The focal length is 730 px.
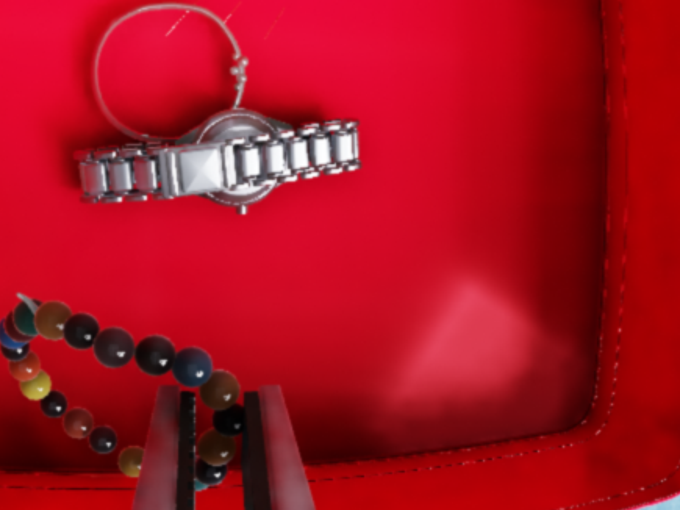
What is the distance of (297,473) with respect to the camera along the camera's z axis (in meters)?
0.126

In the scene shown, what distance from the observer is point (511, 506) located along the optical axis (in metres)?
0.223

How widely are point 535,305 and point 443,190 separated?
0.197 feet

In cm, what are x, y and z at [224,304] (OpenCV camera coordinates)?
(-3.8, 1.7, 24.0)

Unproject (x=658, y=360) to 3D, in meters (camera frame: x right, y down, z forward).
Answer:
(0.116, 0.041, 0.249)

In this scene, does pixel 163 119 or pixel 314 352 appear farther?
pixel 314 352

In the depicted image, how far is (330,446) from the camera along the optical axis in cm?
25.8

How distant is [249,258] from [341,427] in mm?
70

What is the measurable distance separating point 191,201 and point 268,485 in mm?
129

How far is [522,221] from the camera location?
0.879 ft

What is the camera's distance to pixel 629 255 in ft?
0.870

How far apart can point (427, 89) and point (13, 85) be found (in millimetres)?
141

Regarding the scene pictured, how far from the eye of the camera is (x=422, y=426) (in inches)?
10.51

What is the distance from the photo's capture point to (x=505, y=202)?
26.5 centimetres

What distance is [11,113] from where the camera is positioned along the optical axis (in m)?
0.212
